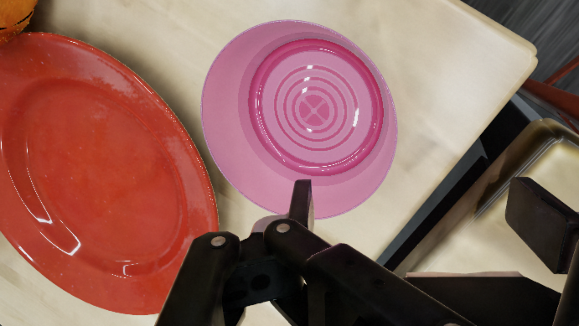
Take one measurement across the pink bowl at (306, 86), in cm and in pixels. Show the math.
Actual span ≈ 12.2 cm
Opposite edges: (225, 46), (372, 193)
Span in pixels = √((372 - 225)² + (193 - 46)²) = 208 px
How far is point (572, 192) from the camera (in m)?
0.22
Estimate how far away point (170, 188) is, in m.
0.30
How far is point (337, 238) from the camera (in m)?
0.28
